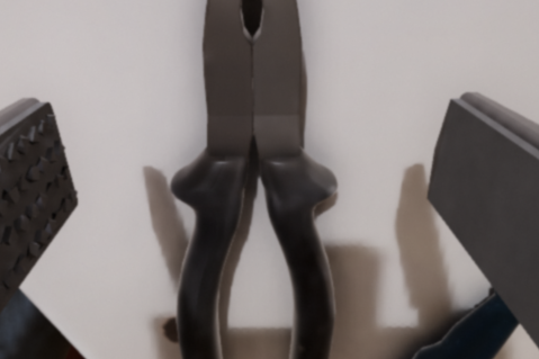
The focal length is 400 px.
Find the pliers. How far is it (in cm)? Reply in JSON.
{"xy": [251, 98], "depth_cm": 11.3}
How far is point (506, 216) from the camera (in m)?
0.07
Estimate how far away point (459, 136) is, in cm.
8.0
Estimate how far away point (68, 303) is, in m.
0.18
